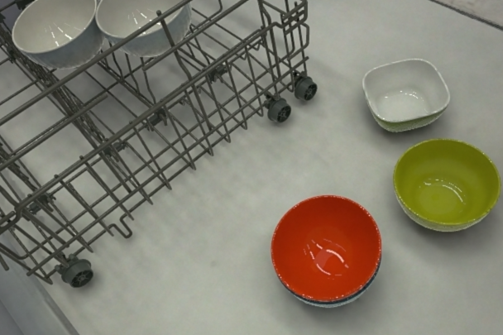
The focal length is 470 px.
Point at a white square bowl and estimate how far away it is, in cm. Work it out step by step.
Pixel: (416, 83)
Edge pixels: (368, 104), (445, 83)
Apparent span = √((445 − 368)² + (104 − 83)²) = 80 px
Actual span ≈ 10.3 cm
Distance = focal length × actual span ÷ apparent span = 470 × 10.3 ÷ 80 = 60.5 cm
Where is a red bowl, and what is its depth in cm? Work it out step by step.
Pixel: (325, 261)
Edge pixels: (287, 287), (365, 209)
Apparent span = √((365 − 287)² + (287 − 209)²) = 110 px
Actual span ≈ 11.3 cm
Distance = focal length × actual span ÷ apparent span = 470 × 11.3 ÷ 110 = 48.3 cm
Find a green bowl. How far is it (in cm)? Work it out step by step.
Pixel: (423, 179)
Edge pixels: (410, 148), (481, 219)
Apparent span = √((481 − 410)² + (219 − 148)²) = 100 px
Actual span ≈ 11.5 cm
Distance = focal length × actual span ÷ apparent span = 470 × 11.5 ÷ 100 = 54.0 cm
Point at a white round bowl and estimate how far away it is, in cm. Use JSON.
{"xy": [47, 26], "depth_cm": 65.2}
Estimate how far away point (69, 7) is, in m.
0.653
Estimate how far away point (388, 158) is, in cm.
60.6
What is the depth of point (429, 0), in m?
0.761
